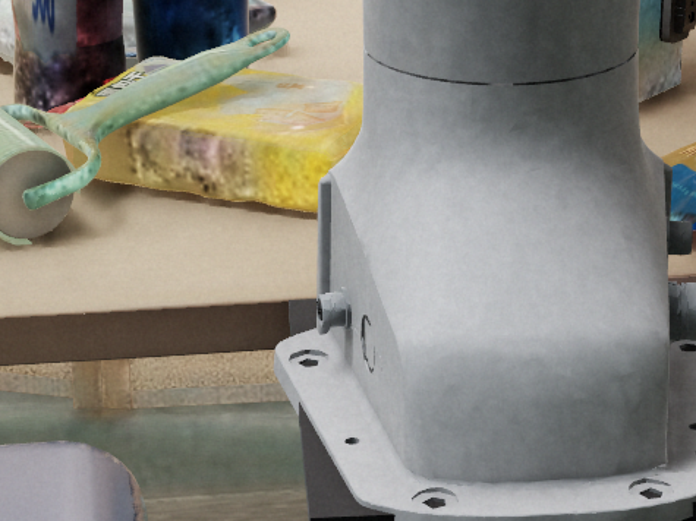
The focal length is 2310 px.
**Question:** The spot at pixel (632, 87) to the green lint roller at (30, 189), how far (cm)? Tell me briefly.
**Answer:** approx 32.6 cm

**Question:** Based on this photo, what's the distance between the spot at pixel (267, 226) and the spot at pixel (241, 229) (cm)? Tell me briefly.
**Answer:** Approximately 1.3 cm.

**Question:** Measure the straight-line distance from the spot at pixel (667, 430) to the spot at pixel (226, 252). [cm] Tell me briefly.
**Answer:** Around 28.3 cm, point to point.

**Question:** Estimate the camera's range to the spot at pixel (282, 10). [cm] Answer in a sentence.
**Answer:** It's roughly 148.2 cm from the lens.

**Question:** Calculate the distance from the spot at pixel (282, 10) to the spot at pixel (622, 327). [cm] Tell me briefly.
**Answer:** approx 67.4 cm

**Question:** What's the camera depth reading for the spot at pixel (267, 226) (cm)? Answer in a sentence.
**Answer:** I'd estimate 113.0 cm.

**Question:** Which is at a greater distance from the camera, the spot at pixel (622, 327) or the green lint roller at (30, 189)? Answer in a sentence.
**Answer:** My answer is the green lint roller at (30, 189).

